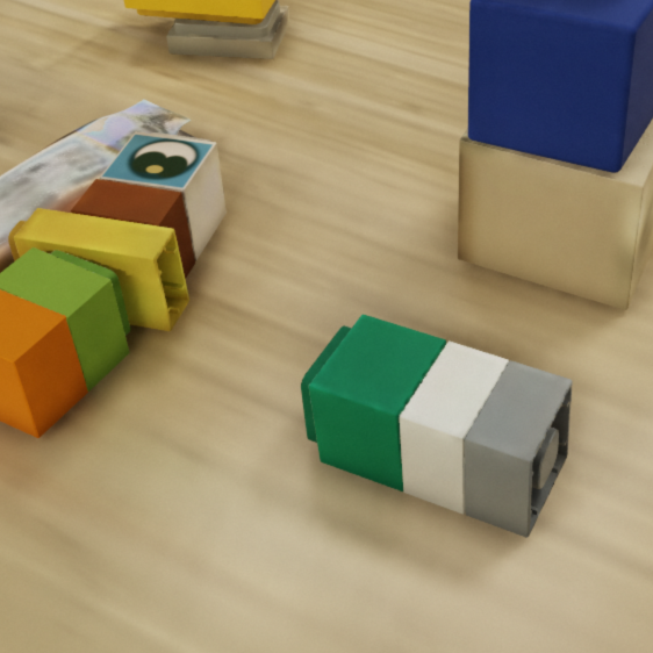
Prompt: Is the spot at pixel [42, 110] farther from the camera than the spot at pixel [191, 553], or is it the other way around?
Response: spot at pixel [42, 110]

Prompt: If you measured straight from the blue toy block at [533, 48] to the wooden block at [600, 241] with a ruler, what would you get in centimetres?
Response: 6.9

Prompt: please estimate depth for the wooden block at [600, 241]
I need it in centimetres.
Response: 38.4

Prompt: Roughly how far is the spot at pixel [191, 553] from the spot at pixel [407, 163] in the actual scene in centimetres?
Response: 18.7

Prompt: between the spot at pixel [568, 79] and the spot at pixel [417, 83] which is further from camera
Response: spot at pixel [417, 83]

Prompt: Give the depth of the blue toy block at [533, 48] relative to the camera. I need it in centimetres.
Response: 35.1

Prompt: Estimate depth: the spot at pixel [552, 327]. I need it in centimetres.
Response: 39.6

